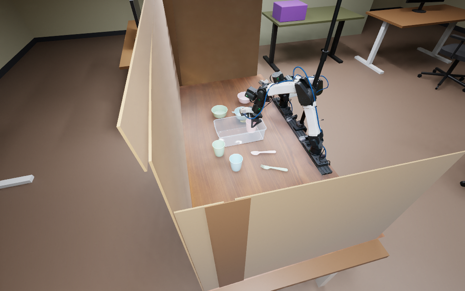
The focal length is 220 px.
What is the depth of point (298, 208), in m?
0.582
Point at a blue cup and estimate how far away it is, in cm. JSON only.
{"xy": [235, 166], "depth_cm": 124.3}
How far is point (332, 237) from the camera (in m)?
0.824
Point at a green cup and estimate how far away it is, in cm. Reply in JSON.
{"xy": [217, 146], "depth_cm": 138.6}
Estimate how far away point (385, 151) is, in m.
2.414
